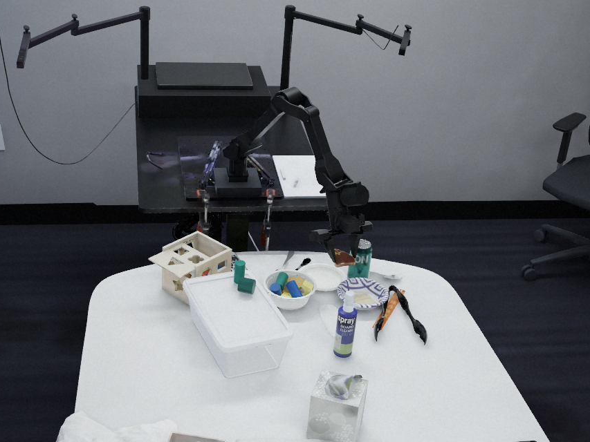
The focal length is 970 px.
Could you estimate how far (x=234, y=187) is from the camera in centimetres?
300.1

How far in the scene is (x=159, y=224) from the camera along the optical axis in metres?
4.624

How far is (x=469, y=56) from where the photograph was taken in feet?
14.664

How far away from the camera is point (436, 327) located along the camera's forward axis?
9.011 feet

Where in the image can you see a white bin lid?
(223,314)

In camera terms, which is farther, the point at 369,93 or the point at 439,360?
the point at 369,93

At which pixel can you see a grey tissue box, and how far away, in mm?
(342,425), 2254 mm

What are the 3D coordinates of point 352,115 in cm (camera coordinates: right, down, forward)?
(26.8, -49.2, 452.3)

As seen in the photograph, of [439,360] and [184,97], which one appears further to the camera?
[184,97]

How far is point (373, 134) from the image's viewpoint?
4.590 meters

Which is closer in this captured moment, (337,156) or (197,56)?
(197,56)

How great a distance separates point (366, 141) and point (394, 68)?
0.381 m

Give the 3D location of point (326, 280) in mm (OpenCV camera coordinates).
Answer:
(94, 178, 2915)

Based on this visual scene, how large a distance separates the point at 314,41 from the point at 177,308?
1940mm

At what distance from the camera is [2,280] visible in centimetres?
411.1

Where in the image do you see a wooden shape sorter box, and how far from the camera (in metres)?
(171, 268), 2.665 metres

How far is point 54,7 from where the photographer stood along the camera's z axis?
4.055m

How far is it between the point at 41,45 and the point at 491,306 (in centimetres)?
223.8

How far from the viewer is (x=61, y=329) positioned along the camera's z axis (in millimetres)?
3844

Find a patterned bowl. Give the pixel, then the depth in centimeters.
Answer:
(357, 282), 286.6 centimeters

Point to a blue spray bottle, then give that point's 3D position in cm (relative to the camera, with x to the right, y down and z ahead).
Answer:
[345,312], at (13.2, 23.9, 252.8)

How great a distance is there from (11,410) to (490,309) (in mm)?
2030
